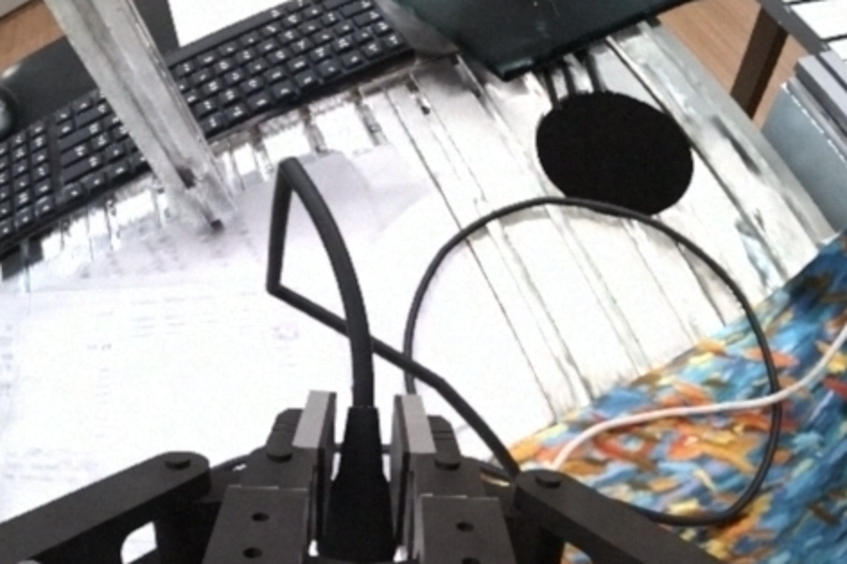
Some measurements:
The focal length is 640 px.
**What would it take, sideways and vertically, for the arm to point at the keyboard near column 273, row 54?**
8cm left and 16cm up

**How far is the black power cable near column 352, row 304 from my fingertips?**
approx. 3cm

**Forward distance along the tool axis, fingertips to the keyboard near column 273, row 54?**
approx. 37cm

